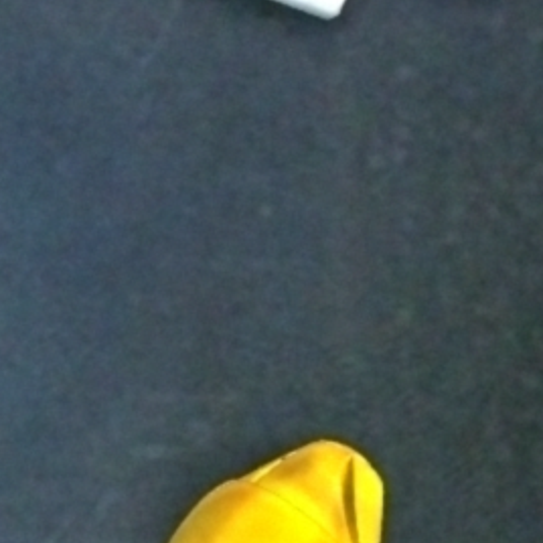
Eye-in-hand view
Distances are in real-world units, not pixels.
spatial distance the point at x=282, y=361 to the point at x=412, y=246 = 30 mm
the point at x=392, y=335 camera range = 143 mm
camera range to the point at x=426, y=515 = 142 mm
